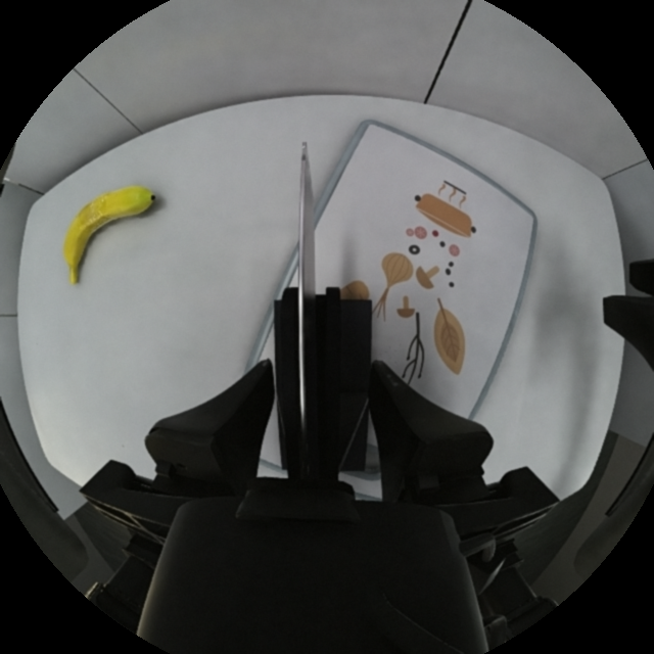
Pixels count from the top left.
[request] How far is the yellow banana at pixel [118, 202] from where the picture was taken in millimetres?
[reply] 180 mm.
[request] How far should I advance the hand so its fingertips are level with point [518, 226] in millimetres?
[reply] 115 mm.
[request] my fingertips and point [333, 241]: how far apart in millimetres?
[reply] 121 mm.
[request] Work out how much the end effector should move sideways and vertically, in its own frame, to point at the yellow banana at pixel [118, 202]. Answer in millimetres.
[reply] Left: 223 mm and up: 125 mm.
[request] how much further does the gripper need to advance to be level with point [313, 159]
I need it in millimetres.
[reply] 148 mm.
